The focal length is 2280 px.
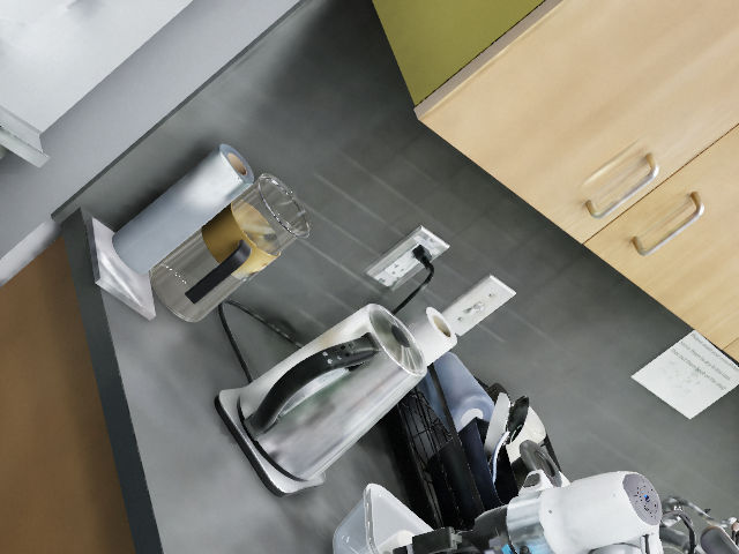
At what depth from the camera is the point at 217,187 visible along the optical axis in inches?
117.12

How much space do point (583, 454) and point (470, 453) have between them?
0.524 meters

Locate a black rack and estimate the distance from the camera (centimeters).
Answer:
[476, 500], 318.8 centimeters

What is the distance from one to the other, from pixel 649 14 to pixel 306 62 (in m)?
0.520

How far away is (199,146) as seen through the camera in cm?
304.3

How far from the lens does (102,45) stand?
3.077m

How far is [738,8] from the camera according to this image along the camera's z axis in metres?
2.699

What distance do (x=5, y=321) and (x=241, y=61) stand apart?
0.491 meters

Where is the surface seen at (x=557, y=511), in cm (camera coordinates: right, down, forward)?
(23.3, 29.2, 283.0)

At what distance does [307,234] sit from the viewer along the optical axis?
3.062 meters

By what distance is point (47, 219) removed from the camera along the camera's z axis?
308.2 cm

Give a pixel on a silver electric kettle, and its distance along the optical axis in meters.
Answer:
(352, 372), 2.939 meters

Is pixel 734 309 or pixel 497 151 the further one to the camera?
pixel 734 309

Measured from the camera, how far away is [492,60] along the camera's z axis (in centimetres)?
265.8

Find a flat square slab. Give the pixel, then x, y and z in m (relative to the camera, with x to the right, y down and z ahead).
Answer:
[101,236], at (-0.357, -0.054, 3.028)

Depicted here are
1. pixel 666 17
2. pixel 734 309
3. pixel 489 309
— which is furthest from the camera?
pixel 489 309

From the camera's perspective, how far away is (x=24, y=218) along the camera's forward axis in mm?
3115

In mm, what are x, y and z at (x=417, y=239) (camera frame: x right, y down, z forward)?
(69, -54, 3266)

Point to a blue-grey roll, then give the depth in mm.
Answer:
[137, 238], 3018 mm

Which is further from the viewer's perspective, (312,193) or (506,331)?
(506,331)

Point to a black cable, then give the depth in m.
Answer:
[246,371], 3.140 m

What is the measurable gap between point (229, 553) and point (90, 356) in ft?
1.068
